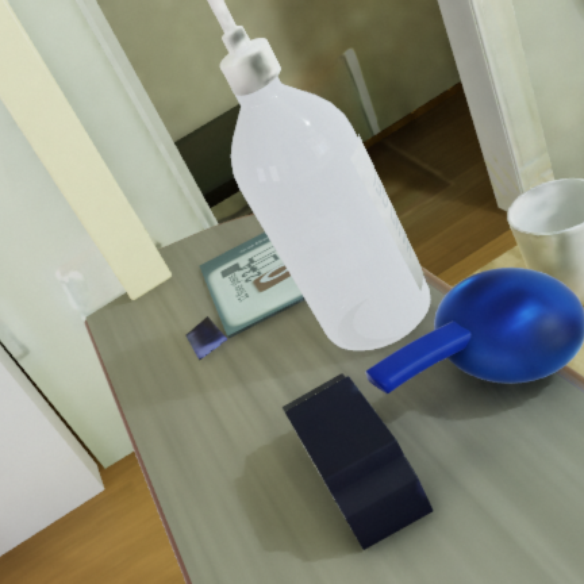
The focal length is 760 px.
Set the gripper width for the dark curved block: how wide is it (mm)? 44
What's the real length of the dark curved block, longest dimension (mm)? 100
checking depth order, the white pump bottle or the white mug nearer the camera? white pump bottle
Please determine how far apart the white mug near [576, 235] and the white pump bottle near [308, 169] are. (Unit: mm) 319
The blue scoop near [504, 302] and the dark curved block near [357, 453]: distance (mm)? 128
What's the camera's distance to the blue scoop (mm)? 443
